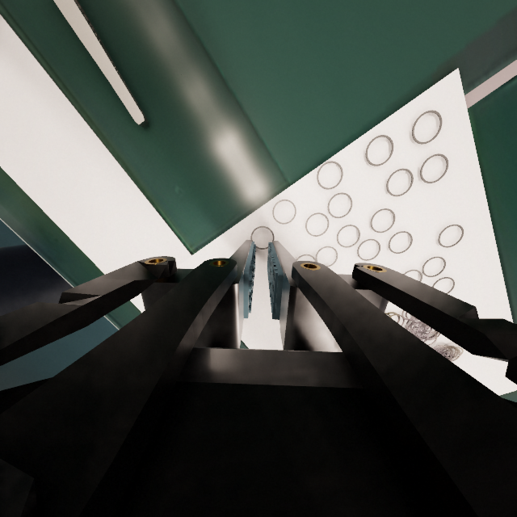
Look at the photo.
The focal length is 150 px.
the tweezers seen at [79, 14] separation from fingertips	169 mm.
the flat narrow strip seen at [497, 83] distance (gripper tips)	179 mm.
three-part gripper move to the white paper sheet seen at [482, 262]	180 mm right, 7 mm down and 8 mm forward.
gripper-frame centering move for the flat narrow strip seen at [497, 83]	143 mm right and 107 mm up.
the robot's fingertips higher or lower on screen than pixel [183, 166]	Lower.
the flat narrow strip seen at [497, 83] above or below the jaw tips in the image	Above.
